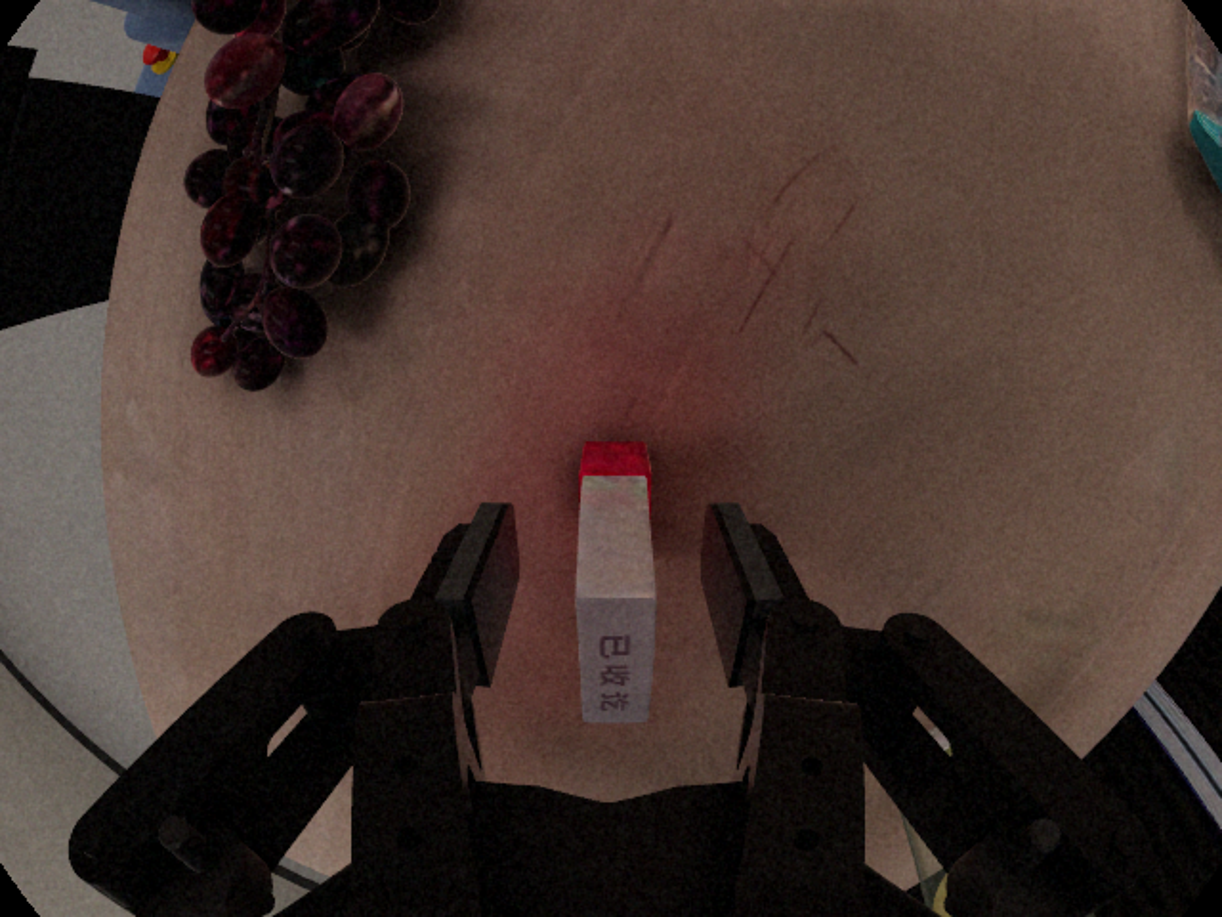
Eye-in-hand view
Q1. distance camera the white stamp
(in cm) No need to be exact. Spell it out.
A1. Twelve centimetres

